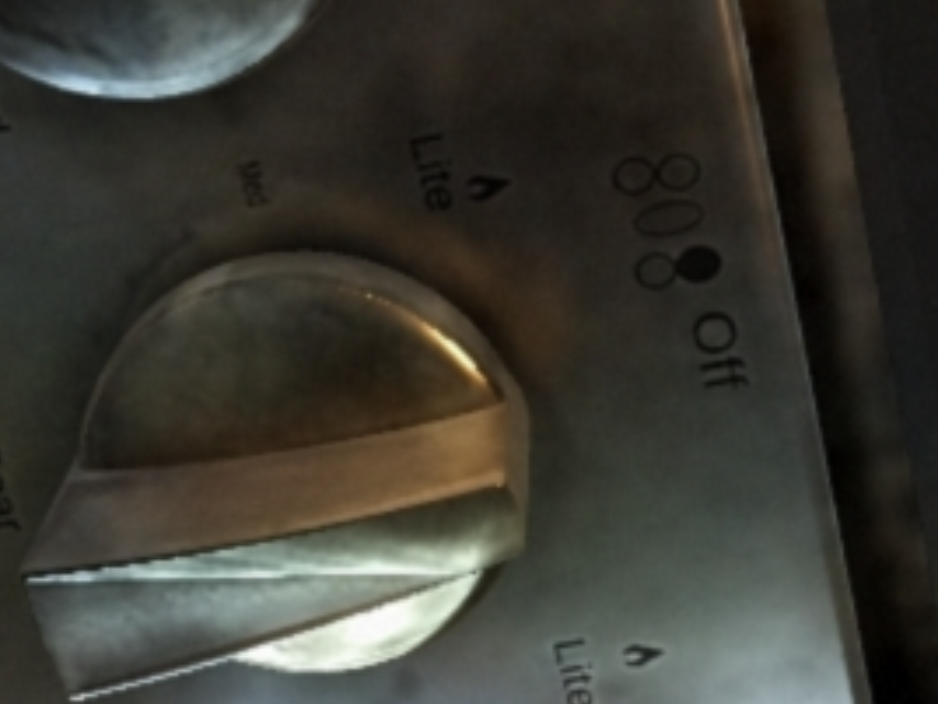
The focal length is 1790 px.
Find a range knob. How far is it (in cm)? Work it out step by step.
Location: (204, 478)
Opposite edges: (60, 488), (528, 438)
Apparent size = sqrt((528 - 60)**2 + (488 - 438)**2) = 471 px
True size ~ 5.3 cm
Distance from the camera = focal length * true size / apparent size = 1790 * 5.3 / 471 = 20.1 cm
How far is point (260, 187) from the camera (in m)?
0.20
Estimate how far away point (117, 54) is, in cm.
18.6
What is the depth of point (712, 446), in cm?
21.4
